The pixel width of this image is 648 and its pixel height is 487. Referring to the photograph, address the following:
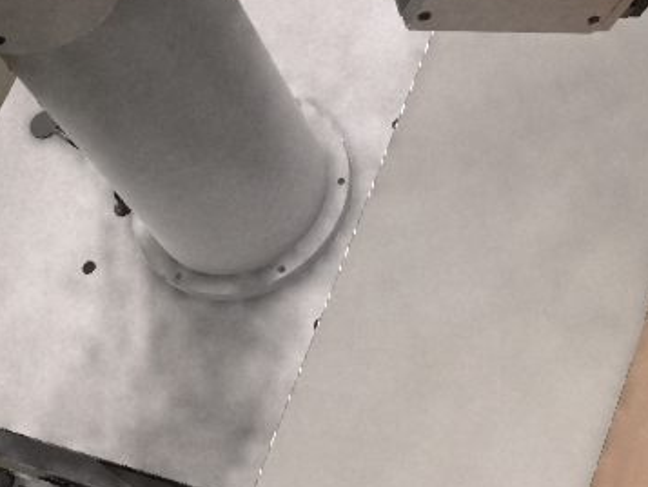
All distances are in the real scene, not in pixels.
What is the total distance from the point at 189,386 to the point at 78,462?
20.9 cm

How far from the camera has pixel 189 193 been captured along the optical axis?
3.524ft

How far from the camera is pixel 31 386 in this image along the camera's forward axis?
47.71 inches

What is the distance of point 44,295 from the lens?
4.097ft

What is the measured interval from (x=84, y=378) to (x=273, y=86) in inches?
11.78

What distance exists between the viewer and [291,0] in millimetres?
1315

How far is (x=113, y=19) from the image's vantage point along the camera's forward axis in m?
0.901

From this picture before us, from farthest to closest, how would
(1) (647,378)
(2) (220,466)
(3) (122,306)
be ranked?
(3) (122,306) → (2) (220,466) → (1) (647,378)

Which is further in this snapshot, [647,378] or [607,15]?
[647,378]

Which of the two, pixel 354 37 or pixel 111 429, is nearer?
pixel 111 429

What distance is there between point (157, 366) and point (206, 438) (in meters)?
0.080

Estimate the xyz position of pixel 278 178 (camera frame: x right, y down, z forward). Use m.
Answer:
(-0.034, -0.049, 1.117)

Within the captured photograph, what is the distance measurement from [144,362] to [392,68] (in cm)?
32.4

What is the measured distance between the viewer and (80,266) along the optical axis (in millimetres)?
1251

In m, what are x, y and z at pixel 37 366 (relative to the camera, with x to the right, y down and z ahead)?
(-0.235, 0.100, 1.219)

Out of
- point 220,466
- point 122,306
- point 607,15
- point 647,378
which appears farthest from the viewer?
point 122,306

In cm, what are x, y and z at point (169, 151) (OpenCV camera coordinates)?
(-10.7, -6.4, 102.5)

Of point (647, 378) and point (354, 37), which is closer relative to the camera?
point (647, 378)

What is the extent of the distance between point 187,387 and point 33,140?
0.989 ft

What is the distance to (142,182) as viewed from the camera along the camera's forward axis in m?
1.062

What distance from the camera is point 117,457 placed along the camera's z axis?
1.160 metres

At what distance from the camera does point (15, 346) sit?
4.049ft
